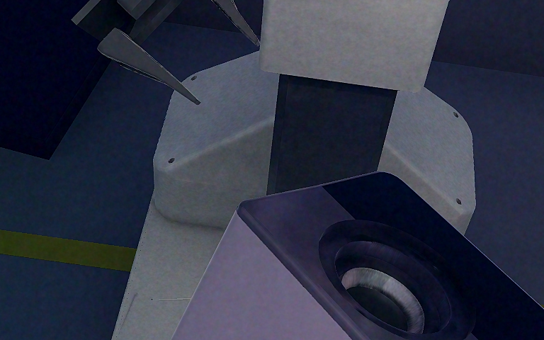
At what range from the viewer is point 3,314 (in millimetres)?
1457

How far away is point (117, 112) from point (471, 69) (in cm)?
82.8

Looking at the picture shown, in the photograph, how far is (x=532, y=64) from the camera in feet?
6.584

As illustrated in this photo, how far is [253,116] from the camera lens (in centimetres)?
119.9

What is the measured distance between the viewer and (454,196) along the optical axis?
3.999 feet

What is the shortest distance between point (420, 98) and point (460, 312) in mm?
907

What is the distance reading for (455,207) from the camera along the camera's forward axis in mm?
1214

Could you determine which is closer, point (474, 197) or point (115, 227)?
point (474, 197)

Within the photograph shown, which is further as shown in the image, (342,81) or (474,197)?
(474,197)

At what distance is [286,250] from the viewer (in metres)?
0.392

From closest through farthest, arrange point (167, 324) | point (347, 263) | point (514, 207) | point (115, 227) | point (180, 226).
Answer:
point (347, 263)
point (167, 324)
point (180, 226)
point (115, 227)
point (514, 207)

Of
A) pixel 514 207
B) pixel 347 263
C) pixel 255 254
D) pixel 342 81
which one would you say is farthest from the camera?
pixel 514 207

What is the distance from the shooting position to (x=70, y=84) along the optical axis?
5.768 feet

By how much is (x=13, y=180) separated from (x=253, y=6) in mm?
756

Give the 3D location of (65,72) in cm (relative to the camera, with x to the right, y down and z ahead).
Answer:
(-43.7, -20.6, 178.1)

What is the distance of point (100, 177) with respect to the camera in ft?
5.501

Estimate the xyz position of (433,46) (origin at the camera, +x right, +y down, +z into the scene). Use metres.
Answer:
(0.151, -0.116, 0.786)

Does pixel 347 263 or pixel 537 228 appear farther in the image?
pixel 537 228

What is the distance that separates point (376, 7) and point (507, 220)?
40.58 inches

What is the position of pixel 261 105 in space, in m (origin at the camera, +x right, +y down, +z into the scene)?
(-0.016, -0.092, 1.207)

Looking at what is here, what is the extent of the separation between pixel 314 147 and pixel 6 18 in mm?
1193

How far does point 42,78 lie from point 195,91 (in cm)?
57.7

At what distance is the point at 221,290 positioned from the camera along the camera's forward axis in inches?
16.59
